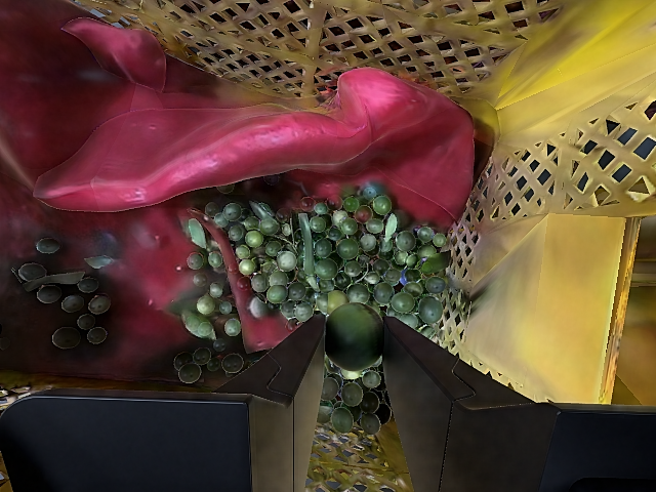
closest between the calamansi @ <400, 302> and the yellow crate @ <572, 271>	The yellow crate.
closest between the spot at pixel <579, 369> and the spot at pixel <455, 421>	The spot at pixel <455, 421>.
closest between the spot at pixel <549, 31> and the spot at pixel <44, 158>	The spot at pixel <549, 31>.
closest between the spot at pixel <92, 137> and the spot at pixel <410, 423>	The spot at pixel <410, 423>.
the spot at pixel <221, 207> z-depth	363 mm.
